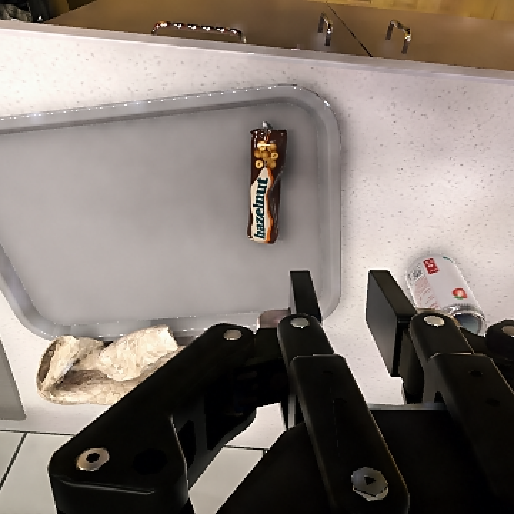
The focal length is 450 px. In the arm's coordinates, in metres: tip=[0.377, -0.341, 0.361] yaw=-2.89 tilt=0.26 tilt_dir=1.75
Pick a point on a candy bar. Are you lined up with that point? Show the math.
Candy bar: at (260, 209)
Where the gripper would land: (294, 79)
Error right in the picture ~ -0.032 m
Error up in the picture ~ -0.120 m
Picture right, in the arm's axes = (cos(yaw), sin(yaw)) = (cos(-2.89), sin(-2.89)) = (-0.969, -0.249)
Picture up, in the arm's axes = (-sin(yaw), cos(yaw)) = (0.249, -0.969)
Move = error right * picture right + error up * picture up = -0.032 * (-0.969, -0.249) + (-0.120) * (0.249, -0.969) = (0.001, 0.124) m
New position = tip + move = (0.377, -0.341) + (0.001, 0.124) = (0.378, -0.217) m
Length of the move = sqrt(0.001**2 + 0.124**2) = 0.124 m
Lined up (within 0.02 m)? 0.124 >= 0.02, so no
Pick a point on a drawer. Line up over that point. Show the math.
Drawer: at (192, 29)
Where the gripper would land: (294, 79)
Error right in the picture ~ -0.108 m
Error up in the picture ~ 0.025 m
Picture right, in the arm's axes = (cos(yaw), sin(yaw)) = (cos(-2.89), sin(-2.89)) = (-0.969, -0.249)
Picture up, in the arm's axes = (-sin(yaw), cos(yaw)) = (0.249, -0.969)
Move = error right * picture right + error up * picture up = -0.108 * (-0.969, -0.249) + 0.025 * (0.249, -0.969) = (0.111, 0.003) m
New position = tip + move = (0.377, -0.341) + (0.111, 0.003) = (0.488, -0.338) m
Length of the move = sqrt(0.111**2 + 0.003**2) = 0.111 m
Already lined up (within 0.02 m)? 0.111 >= 0.02, so no
